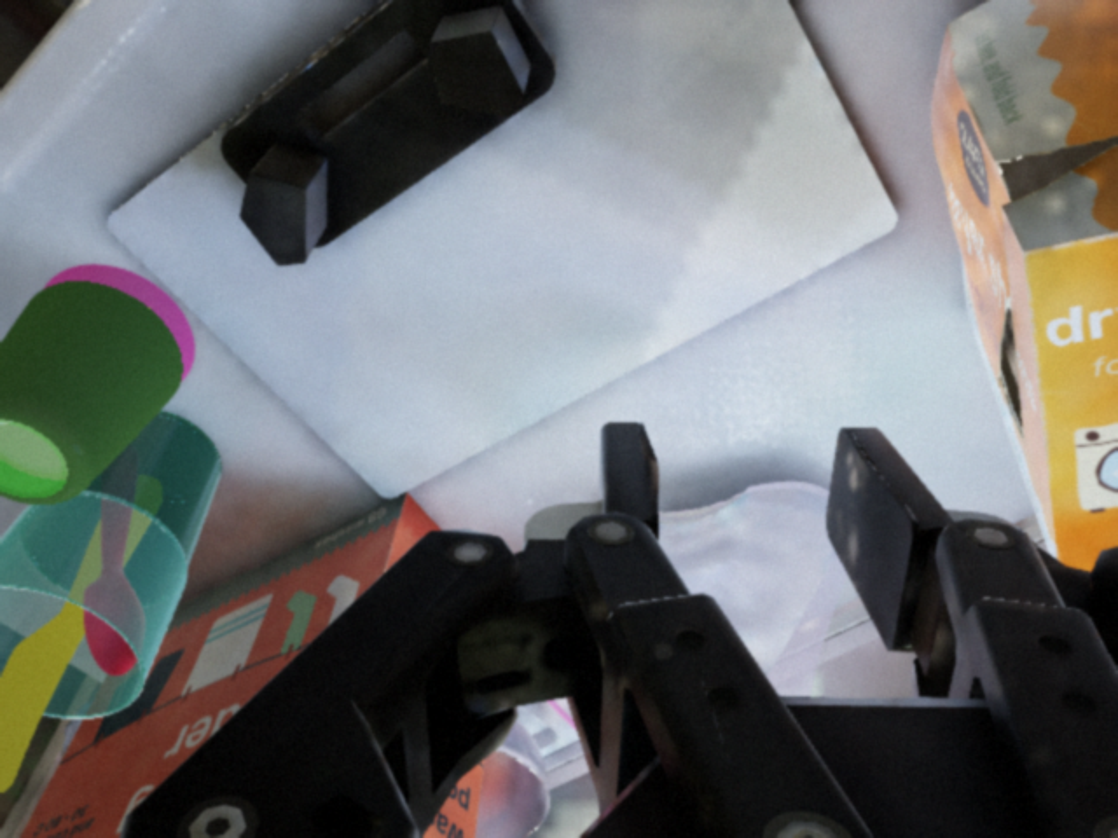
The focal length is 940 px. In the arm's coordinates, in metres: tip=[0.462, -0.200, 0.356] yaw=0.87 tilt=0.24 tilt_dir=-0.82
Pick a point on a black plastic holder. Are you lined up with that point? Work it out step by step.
Black plastic holder: at (308, 166)
Going straight down, the gripper lands at: (659, 67)
Gap right in the picture ~ -0.141 m
Gap up in the picture ~ -0.035 m
Picture right, in the arm's axes = (cos(yaw), sin(yaw)) = (cos(0.87), sin(0.87)) = (0.645, 0.764)
Picture up, in the arm's axes = (-sin(yaw), cos(yaw)) = (-0.764, 0.645)
Move = gap right * picture right + gap up * picture up = -0.141 * (0.645, 0.764) + (-0.035) * (-0.764, 0.645) = (-0.064, -0.130) m
Goal = tip + move = (0.462, -0.200) + (-0.064, -0.130) = (0.398, -0.330) m
Distance to move = sqrt((-0.064)**2 + (-0.130)**2) = 0.145 m
Lined up (within 0.02 m)? 0.145 >= 0.02, so no
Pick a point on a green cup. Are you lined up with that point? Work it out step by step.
Green cup: at (114, 379)
Going straight down, the gripper lands at: (659, 67)
Gap right in the picture ~ -0.230 m
Gap up in the picture ~ -0.122 m
Picture right, in the arm's axes = (cos(yaw), sin(yaw)) = (cos(0.87), sin(0.87)) = (0.645, 0.764)
Picture up, in the arm's axes = (-sin(yaw), cos(yaw)) = (-0.764, 0.645)
Move = gap right * picture right + gap up * picture up = -0.230 * (0.645, 0.764) + (-0.122) * (-0.764, 0.645) = (-0.055, -0.254) m
Goal = tip + move = (0.462, -0.200) + (-0.055, -0.254) = (0.407, -0.454) m
Distance to move = sqrt((-0.055)**2 + (-0.254)**2) = 0.260 m
Lined up (within 0.02 m)? 0.260 >= 0.02, so no
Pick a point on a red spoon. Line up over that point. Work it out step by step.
Red spoon: at (117, 662)
Going straight down, the gripper lands at: (659, 67)
Gap right in the picture ~ -0.217 m
Gap up in the picture ~ -0.208 m
Picture right, in the arm's axes = (cos(yaw), sin(yaw)) = (cos(0.87), sin(0.87)) = (0.645, 0.764)
Picture up, in the arm's axes = (-sin(yaw), cos(yaw)) = (-0.764, 0.645)
Move = gap right * picture right + gap up * picture up = -0.217 * (0.645, 0.764) + (-0.208) * (-0.764, 0.645) = (0.019, -0.300) m
Goal = tip + move = (0.462, -0.200) + (0.019, -0.300) = (0.481, -0.500) m
Distance to move = sqrt(0.019**2 + (-0.300)**2) = 0.301 m
Lined up already (within 0.02 m)? 0.301 >= 0.02, so no
